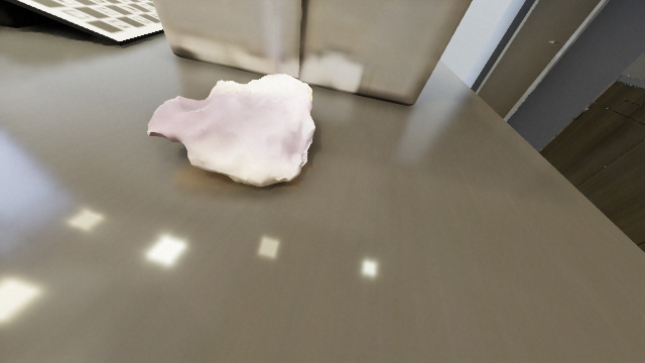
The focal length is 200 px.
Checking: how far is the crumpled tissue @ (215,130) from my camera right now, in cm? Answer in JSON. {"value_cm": 7.2}
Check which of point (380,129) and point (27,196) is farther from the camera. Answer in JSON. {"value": "point (380,129)"}
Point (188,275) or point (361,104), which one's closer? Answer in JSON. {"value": "point (188,275)"}
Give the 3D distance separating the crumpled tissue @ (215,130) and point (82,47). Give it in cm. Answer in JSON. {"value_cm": 20.4}
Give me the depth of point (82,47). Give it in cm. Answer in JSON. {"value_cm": 16.4}
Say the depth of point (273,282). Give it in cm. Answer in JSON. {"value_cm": 5.6}
